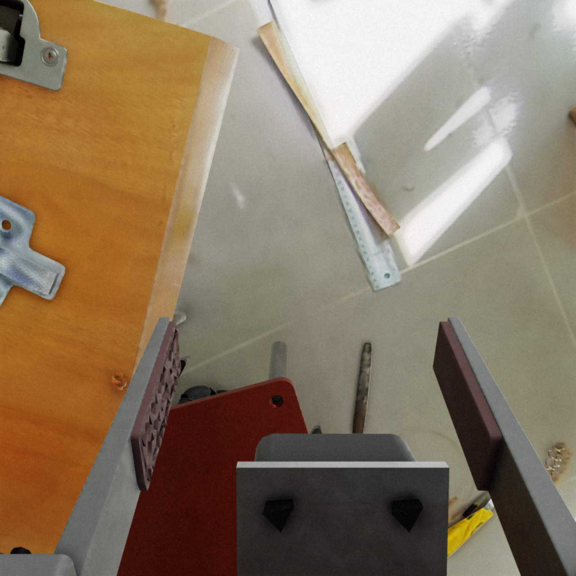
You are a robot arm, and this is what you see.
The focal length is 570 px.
Tell me the distance from the viewpoint to the yellow utility knife near column 455, row 532. Answer: 85.8 cm
Report the point-to-point distance between the metal ruler near column 357, row 214 and the spot at pixel column 175, row 168. Answer: 50.1 cm
Taking depth into account, what's the distance between the light brown strip near column 267, row 41 and the metal file near column 357, row 412? Answer: 51.0 cm
How far is the metal file near column 357, row 412 from where the picture was taken? Answer: 82.1 cm
What distance separates the spot at pixel column 164, row 227 from the brown wooden strip near column 362, row 190? Answer: 49.7 cm
How far into the scene is the spot at pixel column 175, row 168, counting from the camera? Answer: 27.3 cm
